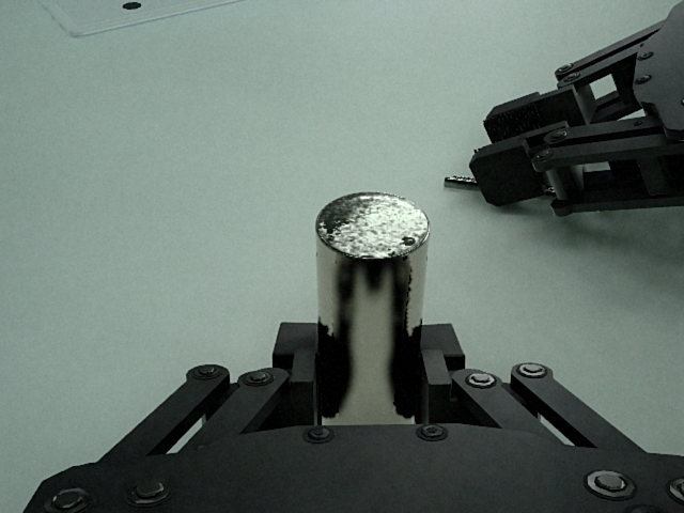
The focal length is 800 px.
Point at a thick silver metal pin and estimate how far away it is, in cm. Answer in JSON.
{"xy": [375, 246], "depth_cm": 13.1}
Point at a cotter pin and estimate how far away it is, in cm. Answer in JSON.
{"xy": [454, 180], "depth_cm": 25.6}
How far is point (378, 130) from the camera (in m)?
0.288
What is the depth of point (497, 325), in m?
0.209
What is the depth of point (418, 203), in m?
0.252
